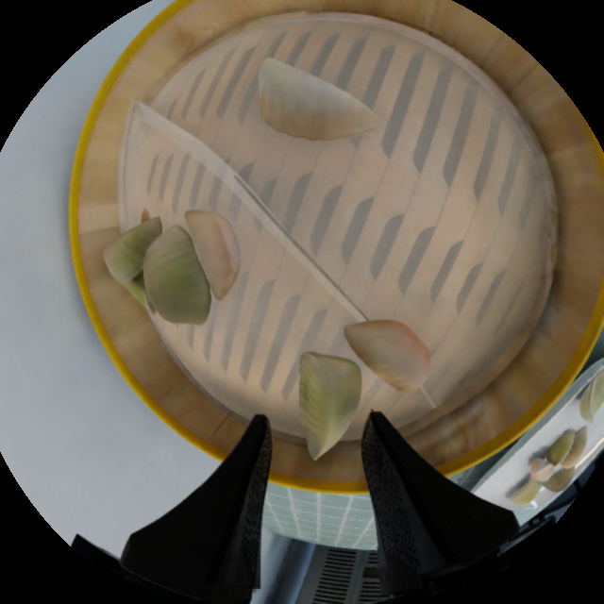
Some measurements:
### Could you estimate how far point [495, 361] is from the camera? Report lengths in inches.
3.0 inches

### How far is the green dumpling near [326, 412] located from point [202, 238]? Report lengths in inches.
3.6 inches

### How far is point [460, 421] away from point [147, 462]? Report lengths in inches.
9.0 inches

